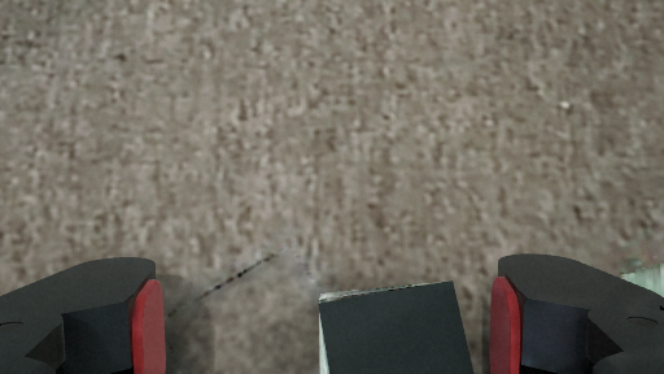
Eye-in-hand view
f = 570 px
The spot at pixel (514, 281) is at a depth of 0.156 m.
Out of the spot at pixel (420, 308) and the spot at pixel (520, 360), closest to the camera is the spot at pixel (520, 360).
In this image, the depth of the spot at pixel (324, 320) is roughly 0.189 m.
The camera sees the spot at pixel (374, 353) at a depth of 0.186 m.
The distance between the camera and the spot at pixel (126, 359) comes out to 0.143 m.
